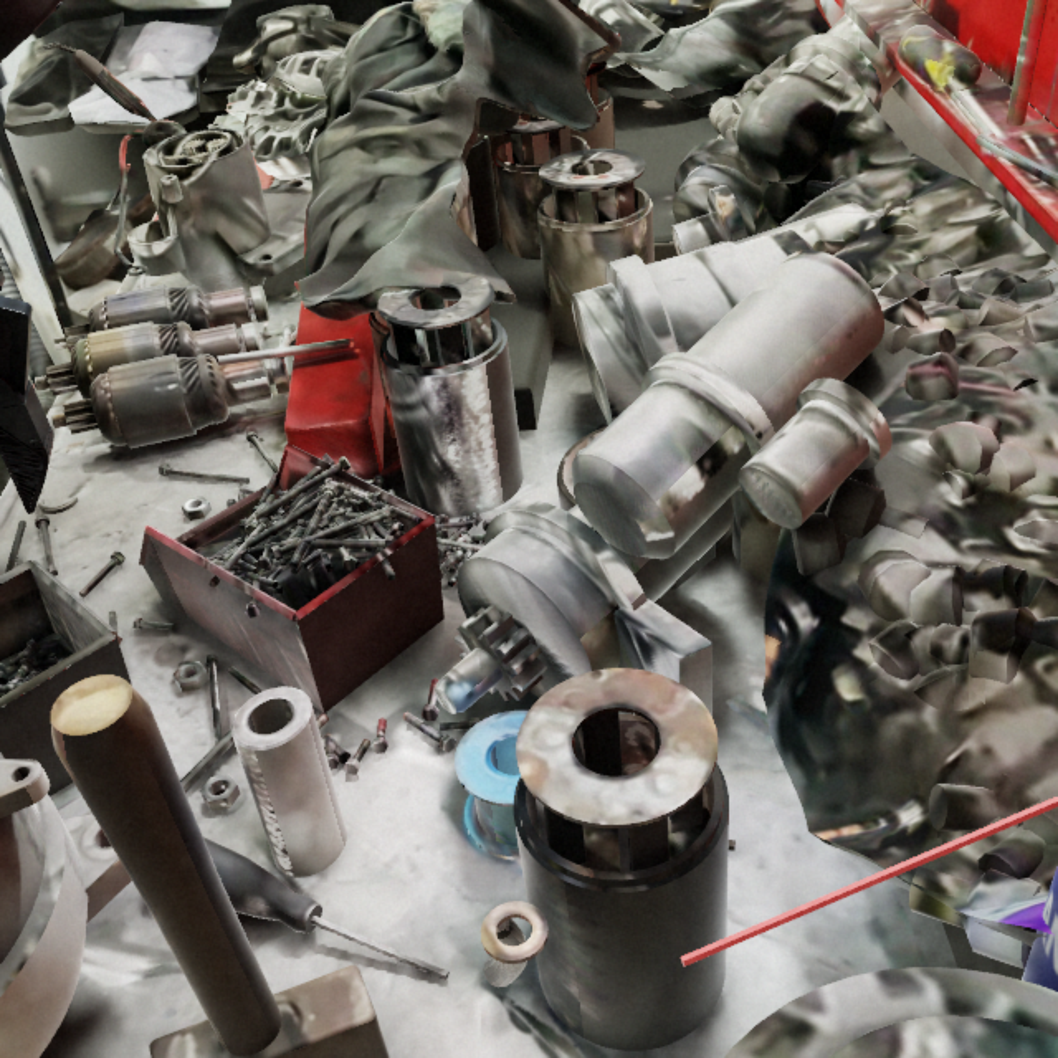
(1) Verify: width of the grey metal bushing > 1.5 cm? Return JSON.
Solution: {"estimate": true}
(2) For the black starter motor near (655, 810) and the black handled screwdriver, whose distance to the camera is larger? Return JSON.
Solution: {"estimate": "black handled screwdriver"}
(3) Please tell me whether the grey green cloth rag near (359, 169) or the grey metal bushing is farther from the camera. Return JSON.
Solution: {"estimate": "grey green cloth rag"}
(4) How far off is the grey starter housing near (701, 437) from whoever took this picture, in centimeters? Return JSON.
Solution: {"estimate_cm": 50.9}
